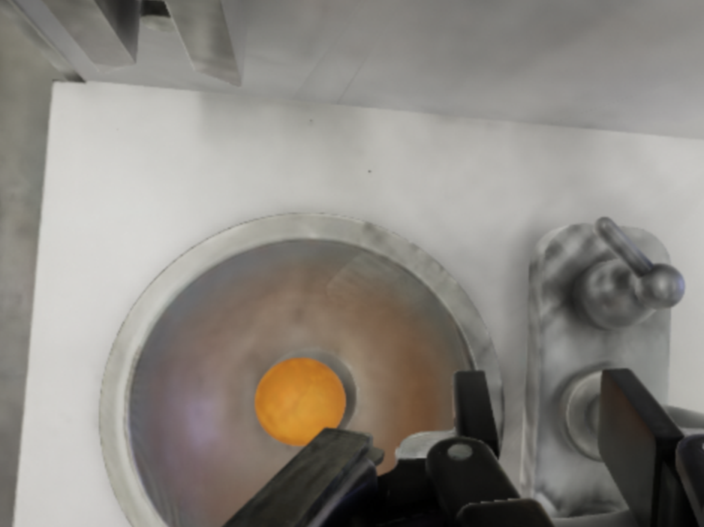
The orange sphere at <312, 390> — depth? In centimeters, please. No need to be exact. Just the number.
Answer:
32
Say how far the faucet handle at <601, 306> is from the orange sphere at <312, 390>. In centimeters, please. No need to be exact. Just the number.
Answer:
13
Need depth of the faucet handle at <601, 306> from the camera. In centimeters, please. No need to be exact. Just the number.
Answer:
27
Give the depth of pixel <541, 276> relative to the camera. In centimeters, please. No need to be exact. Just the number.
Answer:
29
